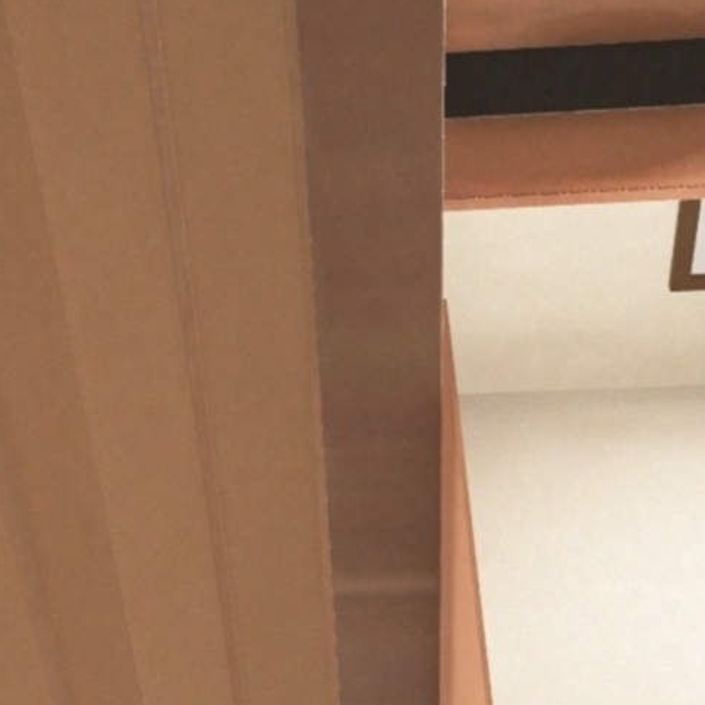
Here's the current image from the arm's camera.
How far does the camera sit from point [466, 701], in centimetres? 22.9cm
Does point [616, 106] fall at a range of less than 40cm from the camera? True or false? False
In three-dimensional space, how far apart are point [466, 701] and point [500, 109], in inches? 21.6in
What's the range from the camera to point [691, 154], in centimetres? 76.5cm
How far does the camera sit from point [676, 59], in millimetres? 745mm
